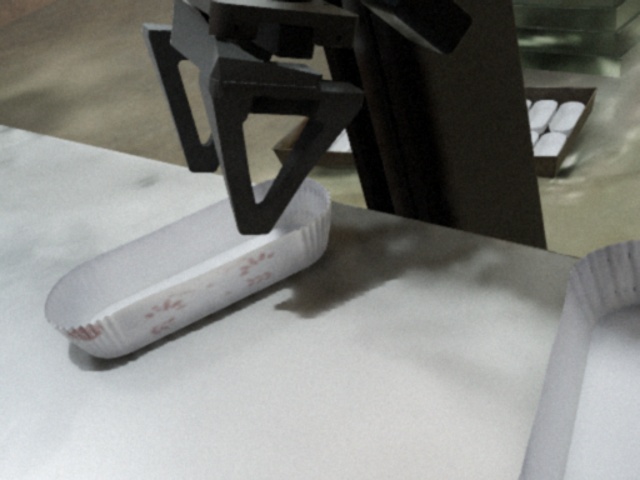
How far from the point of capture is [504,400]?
309 mm

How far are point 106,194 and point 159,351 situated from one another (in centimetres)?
19.6

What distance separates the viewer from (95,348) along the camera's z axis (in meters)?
0.39

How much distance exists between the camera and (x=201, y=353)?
0.38 metres

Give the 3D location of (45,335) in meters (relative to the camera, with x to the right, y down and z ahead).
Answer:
(-0.143, 0.050, 0.431)

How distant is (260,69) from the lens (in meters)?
0.32

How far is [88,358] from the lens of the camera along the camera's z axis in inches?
15.91

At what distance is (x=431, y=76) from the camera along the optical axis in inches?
22.77

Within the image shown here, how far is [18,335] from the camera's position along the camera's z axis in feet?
1.44

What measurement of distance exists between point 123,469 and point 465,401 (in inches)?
5.50

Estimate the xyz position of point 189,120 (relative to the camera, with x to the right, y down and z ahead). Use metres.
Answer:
(-0.068, -0.062, 0.430)

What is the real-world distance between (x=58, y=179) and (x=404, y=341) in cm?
34.8

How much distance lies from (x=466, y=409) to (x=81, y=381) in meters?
0.18

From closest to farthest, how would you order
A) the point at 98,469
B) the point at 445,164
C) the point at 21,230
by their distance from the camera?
the point at 98,469 < the point at 21,230 < the point at 445,164

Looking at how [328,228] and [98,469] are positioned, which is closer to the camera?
[98,469]

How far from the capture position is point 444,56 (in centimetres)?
58.0

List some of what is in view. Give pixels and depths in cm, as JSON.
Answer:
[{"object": "white paper cup", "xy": [126, 301], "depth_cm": 43.6}, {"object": "dark baking tray", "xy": [546, 93], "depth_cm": 222.3}]

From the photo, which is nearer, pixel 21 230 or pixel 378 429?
pixel 378 429
